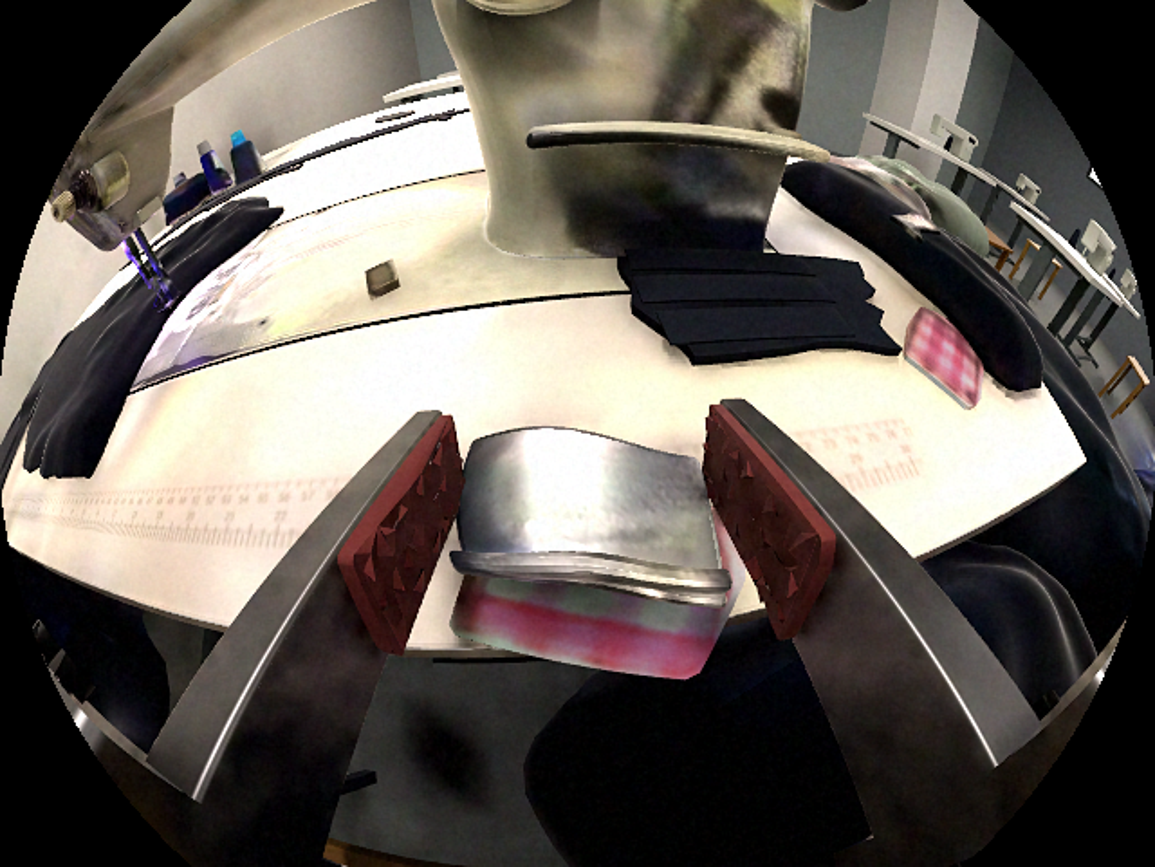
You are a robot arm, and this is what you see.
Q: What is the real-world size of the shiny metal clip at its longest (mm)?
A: 46 mm
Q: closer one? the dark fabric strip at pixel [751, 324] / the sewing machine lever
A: The sewing machine lever
